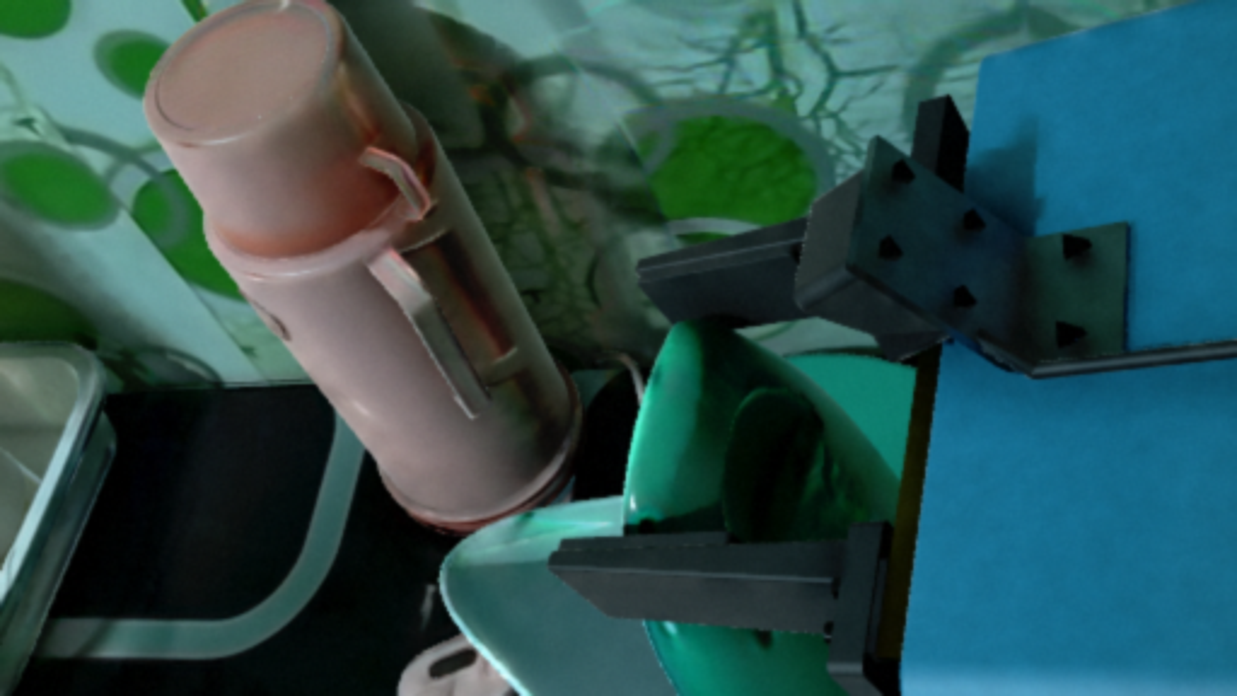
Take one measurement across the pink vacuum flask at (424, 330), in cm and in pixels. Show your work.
Actual size ~ 10.1 cm
Edges: (322, 391), (510, 280)
Size in the image = sqrt((510 - 322)**2 + (391 - 280)**2) = 218 px
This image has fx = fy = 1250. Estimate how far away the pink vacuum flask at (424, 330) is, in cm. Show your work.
Depth = focal length * actual size / size in the image = 1250 * 10.1 / 218 = 57.9 cm
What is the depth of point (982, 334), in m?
0.200
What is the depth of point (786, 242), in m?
0.270
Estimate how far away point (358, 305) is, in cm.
51.7
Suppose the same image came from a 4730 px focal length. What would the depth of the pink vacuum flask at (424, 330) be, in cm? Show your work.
Depth = focal length * actual size / size in the image = 4730 * 10.1 / 218 = 219.1 cm
